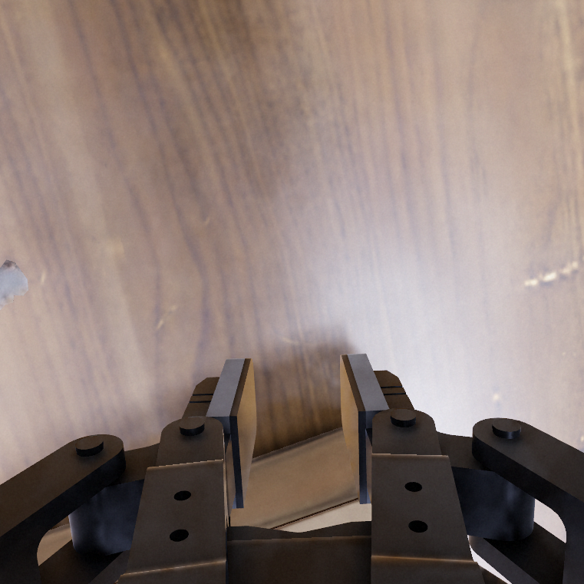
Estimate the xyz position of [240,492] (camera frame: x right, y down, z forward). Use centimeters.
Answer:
(-1.1, 4.3, 12.8)

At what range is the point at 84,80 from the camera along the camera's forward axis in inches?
9.17

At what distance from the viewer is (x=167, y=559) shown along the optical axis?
0.07m

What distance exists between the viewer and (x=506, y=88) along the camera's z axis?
0.23 metres

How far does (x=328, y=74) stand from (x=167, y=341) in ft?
0.42

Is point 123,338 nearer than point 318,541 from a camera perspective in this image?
No

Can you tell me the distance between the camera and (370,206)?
241mm

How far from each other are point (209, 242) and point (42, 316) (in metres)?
0.08

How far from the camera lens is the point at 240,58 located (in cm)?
23.2

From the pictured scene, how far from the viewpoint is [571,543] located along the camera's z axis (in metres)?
0.09

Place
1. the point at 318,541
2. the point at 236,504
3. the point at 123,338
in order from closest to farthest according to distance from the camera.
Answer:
1. the point at 318,541
2. the point at 236,504
3. the point at 123,338

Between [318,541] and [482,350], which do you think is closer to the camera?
[318,541]

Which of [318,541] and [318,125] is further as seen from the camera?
[318,125]

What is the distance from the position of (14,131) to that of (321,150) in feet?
0.40

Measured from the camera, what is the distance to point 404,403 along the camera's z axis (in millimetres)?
134

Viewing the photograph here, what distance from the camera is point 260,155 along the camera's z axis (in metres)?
0.24

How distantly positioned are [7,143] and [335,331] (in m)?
0.15

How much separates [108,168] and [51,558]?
0.17 m

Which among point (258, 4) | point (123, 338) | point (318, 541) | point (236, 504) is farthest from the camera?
point (123, 338)

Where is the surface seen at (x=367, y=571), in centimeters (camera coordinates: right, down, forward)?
(1.0, 3.7, 7.8)

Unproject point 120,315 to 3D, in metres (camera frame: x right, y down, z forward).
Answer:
(-0.072, 0.010, 0.248)

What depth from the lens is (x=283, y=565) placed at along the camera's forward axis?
0.260ft

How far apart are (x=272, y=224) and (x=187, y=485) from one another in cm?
16.4
